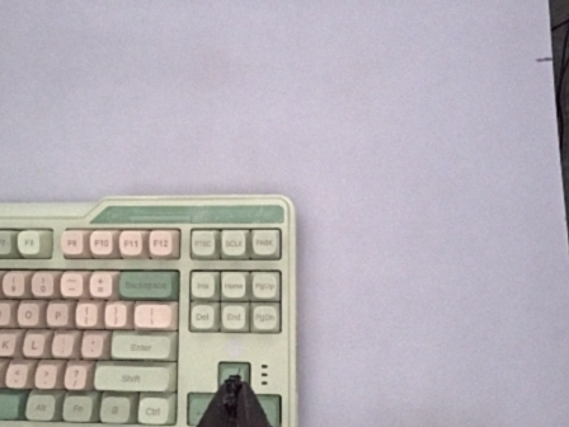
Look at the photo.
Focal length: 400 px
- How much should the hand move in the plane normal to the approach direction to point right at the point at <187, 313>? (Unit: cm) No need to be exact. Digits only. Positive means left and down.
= [+3, +7]
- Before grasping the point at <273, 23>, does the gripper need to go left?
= No
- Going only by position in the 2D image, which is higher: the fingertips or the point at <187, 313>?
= The point at <187, 313>
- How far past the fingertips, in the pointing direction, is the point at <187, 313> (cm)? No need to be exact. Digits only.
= 14
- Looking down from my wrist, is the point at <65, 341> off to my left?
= Yes
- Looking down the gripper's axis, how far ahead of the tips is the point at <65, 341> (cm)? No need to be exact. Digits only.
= 14
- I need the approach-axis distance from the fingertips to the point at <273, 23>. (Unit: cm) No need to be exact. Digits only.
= 28
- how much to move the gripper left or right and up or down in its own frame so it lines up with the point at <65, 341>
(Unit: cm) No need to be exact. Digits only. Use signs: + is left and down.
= [+11, +8]
